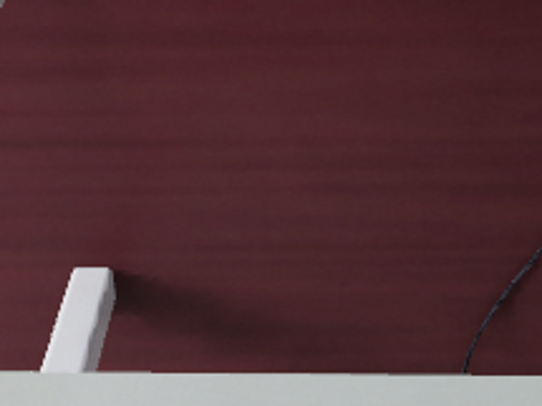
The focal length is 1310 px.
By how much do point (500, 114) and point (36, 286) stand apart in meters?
0.44

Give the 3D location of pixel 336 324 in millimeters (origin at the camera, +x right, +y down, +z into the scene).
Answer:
(61, 112, 1206)

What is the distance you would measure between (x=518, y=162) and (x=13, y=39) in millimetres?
433

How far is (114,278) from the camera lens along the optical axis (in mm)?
1190

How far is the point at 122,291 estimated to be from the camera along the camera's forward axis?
1.20 meters

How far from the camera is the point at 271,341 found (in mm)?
1218

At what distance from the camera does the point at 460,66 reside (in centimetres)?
107.6

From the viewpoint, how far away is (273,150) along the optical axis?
3.676ft

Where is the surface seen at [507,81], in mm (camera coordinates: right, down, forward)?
(197, -100, 1081)

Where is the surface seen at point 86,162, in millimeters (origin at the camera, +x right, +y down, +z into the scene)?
(-157, -34, 1133)

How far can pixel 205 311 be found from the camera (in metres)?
1.20

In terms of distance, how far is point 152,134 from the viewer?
3.667 ft

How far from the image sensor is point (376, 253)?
116.7cm

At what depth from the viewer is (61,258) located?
1.18 meters
